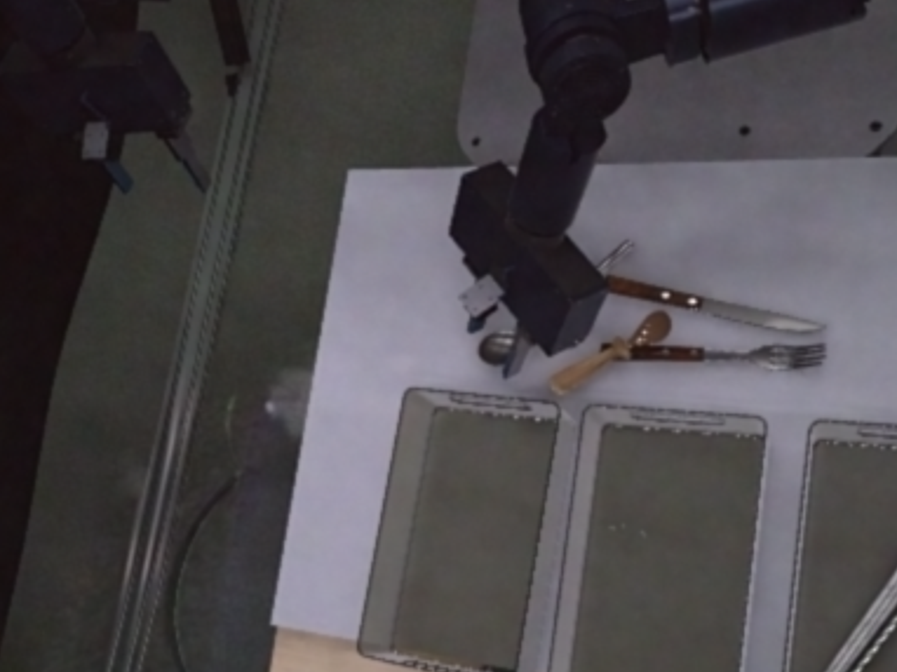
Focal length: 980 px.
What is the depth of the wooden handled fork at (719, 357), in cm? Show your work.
Actual size ~ 18.9 cm
Edge pixels: (611, 359), (826, 356)
Size in the image = sqrt((826 - 611)**2 + (359 - 356)**2) = 215 px
Distance = focal length * actual size / size in the image = 980 * 18.9 / 215 = 86.1 cm
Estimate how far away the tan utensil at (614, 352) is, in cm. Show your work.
Actual size ~ 12.7 cm
Edge pixels: (554, 391), (671, 317)
Size in the image = sqrt((671 - 554)**2 + (391 - 317)**2) = 138 px
Distance = focal length * actual size / size in the image = 980 * 12.7 / 138 = 90.2 cm
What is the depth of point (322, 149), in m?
1.849
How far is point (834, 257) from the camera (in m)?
0.877
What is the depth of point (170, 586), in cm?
180.4
